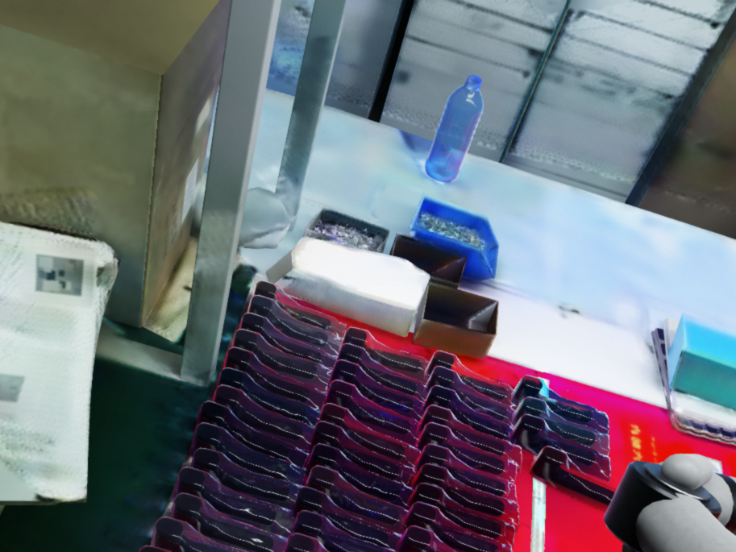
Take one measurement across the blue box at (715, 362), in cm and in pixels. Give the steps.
Physical size ~ 13.5 cm
Endpoints: (703, 400), (728, 328)
Apparent size = sqrt((728 - 703)**2 + (400 - 328)**2) = 76 px
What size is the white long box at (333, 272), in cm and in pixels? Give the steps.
Physical size ~ 23.7 cm
Endpoints: (284, 255), (419, 303)
Apparent size = sqrt((419 - 284)**2 + (303 - 255)**2) = 143 px
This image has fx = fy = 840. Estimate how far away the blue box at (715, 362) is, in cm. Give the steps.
Depth = focal length * physical size / apparent size = 840 * 13.5 / 76 = 149.2 cm
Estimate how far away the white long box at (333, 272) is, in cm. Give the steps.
Depth = focal length * physical size / apparent size = 840 * 23.7 / 143 = 139.2 cm
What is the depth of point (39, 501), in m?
0.92
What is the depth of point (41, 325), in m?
1.04
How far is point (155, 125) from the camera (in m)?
1.05
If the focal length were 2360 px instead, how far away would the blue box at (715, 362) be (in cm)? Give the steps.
Depth = focal length * physical size / apparent size = 2360 * 13.5 / 76 = 419.2 cm
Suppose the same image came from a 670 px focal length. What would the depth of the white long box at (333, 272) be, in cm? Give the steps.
Depth = focal length * physical size / apparent size = 670 * 23.7 / 143 = 111.0 cm
